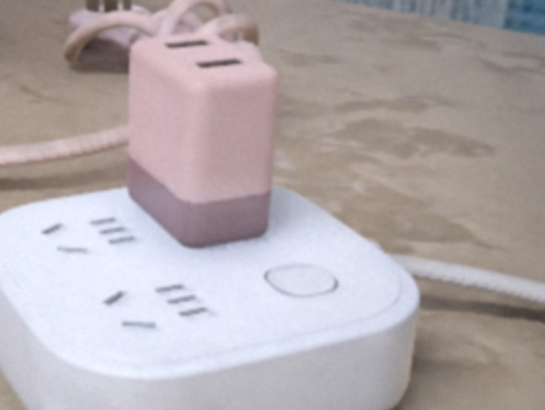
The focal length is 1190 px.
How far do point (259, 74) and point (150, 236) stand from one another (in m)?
0.052

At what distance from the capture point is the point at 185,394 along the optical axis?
253mm

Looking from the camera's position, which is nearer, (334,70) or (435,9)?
(334,70)

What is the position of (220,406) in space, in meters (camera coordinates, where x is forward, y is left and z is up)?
(0.259, 0.011, -0.044)

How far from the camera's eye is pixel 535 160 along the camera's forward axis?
1.525 feet

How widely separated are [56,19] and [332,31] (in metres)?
0.143

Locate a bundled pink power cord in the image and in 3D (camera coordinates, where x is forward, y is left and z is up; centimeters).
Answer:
[105, 35], at (52.2, 7.4, 7.5)

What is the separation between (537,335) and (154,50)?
0.438 feet

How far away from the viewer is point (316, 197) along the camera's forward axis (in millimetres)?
418

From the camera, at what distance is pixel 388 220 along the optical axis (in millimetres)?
404

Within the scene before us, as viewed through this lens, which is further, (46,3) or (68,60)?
(46,3)

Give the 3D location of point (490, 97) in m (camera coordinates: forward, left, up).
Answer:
(0.534, -0.096, 0.047)

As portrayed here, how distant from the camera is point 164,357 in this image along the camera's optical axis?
253 millimetres

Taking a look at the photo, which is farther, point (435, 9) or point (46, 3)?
point (435, 9)

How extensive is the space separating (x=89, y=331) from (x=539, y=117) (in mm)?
301

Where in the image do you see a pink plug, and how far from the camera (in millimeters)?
(181, 169), 294 millimeters

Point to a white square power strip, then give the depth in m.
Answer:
(154,384), 0.249 m

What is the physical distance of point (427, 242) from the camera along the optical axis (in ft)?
1.278

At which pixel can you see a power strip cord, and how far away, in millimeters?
(107, 140), 409 millimeters

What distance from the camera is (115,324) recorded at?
0.868 ft

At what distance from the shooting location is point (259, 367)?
0.260 m
